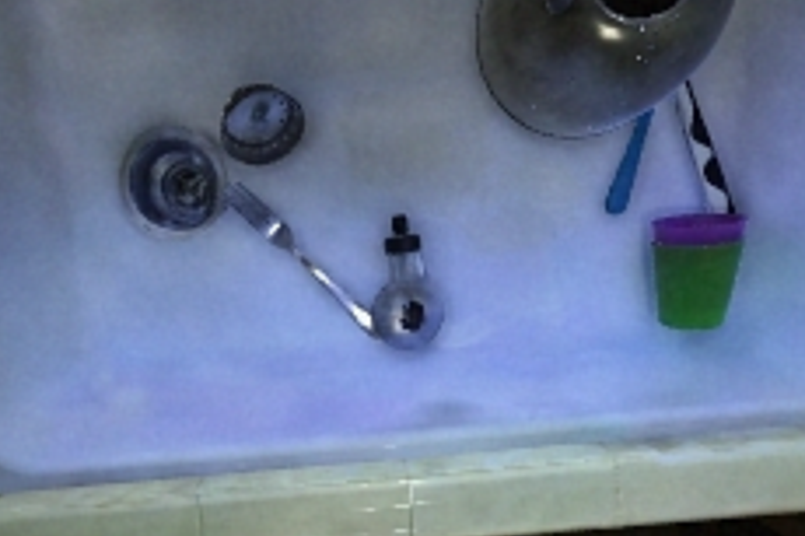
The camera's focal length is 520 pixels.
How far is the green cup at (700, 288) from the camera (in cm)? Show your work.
True size ≈ 8.1 cm
Edge pixels: (697, 245), (704, 329)
Apparent size = √((704 − 697)² + (329 − 245)²) = 84 px
Depth = focal length × true size / apparent size = 520 × 8.1 / 84 = 50.1 cm
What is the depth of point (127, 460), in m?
0.408
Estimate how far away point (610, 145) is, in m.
0.511
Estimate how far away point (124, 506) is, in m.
0.385
